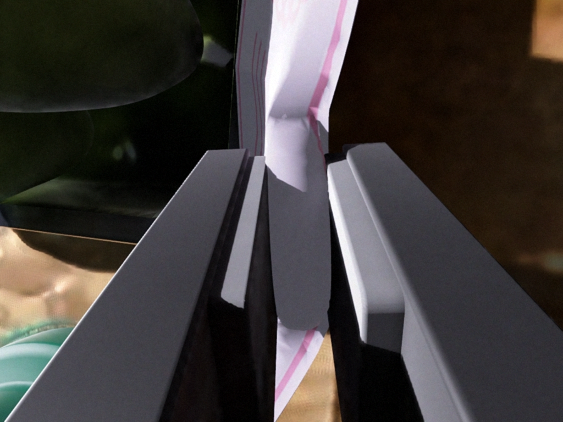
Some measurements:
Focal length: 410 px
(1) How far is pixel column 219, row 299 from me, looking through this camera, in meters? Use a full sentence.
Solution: In this image, the depth of pixel column 219, row 299 is roughly 0.030 m.
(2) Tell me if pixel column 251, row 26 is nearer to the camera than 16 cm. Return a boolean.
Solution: true
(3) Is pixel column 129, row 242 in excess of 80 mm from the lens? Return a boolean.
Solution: true
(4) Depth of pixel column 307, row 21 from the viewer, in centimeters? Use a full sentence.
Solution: The camera is separated from pixel column 307, row 21 by 6.2 cm.
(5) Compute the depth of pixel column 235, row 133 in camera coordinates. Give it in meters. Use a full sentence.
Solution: The range from the camera to pixel column 235, row 133 is 0.130 m.
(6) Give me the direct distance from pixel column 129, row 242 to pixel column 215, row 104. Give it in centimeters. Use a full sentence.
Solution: Between pixel column 129, row 242 and pixel column 215, row 104, the distance is 7.7 cm.
